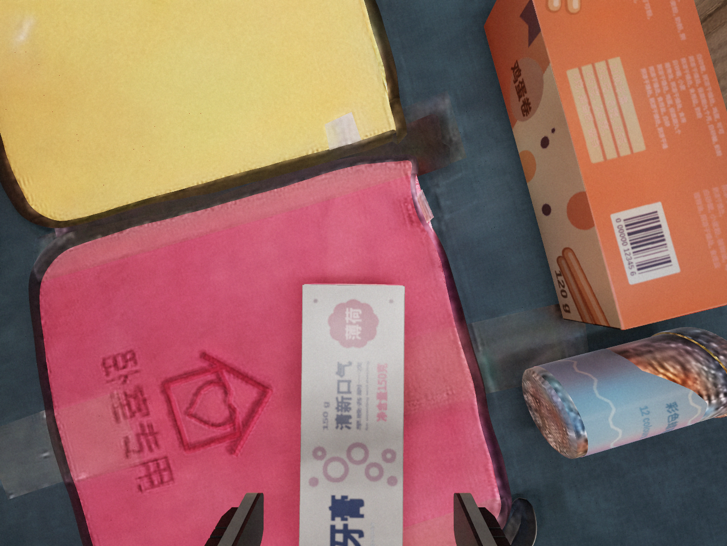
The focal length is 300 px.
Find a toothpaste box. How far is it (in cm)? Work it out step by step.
Location: (337, 478)
Endpoints: (301, 414), (403, 415)
Span in pixels = √((403 − 301)² + (415 − 414)²) = 102 px
Actual span ≈ 5.8 cm
Depth = focal length × actual span ÷ span in pixels = 300 × 5.8 ÷ 102 = 17.1 cm
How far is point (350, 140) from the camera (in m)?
0.219
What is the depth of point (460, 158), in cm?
22.2
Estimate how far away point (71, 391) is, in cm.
21.6
